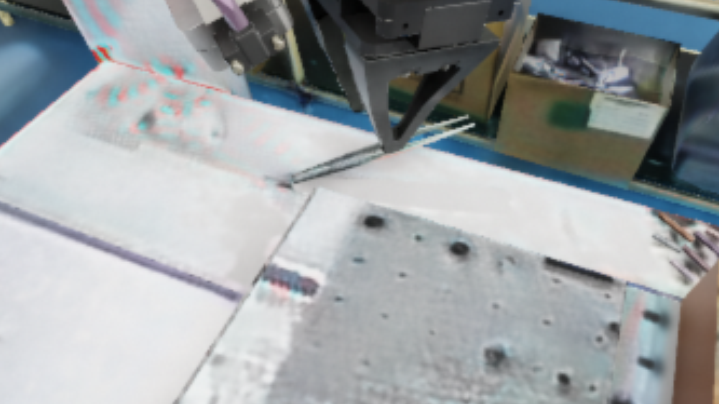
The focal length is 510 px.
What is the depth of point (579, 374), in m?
0.181
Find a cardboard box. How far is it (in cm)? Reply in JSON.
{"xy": [597, 143], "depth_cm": 99.1}
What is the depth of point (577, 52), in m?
1.077
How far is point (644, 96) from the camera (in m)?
0.991
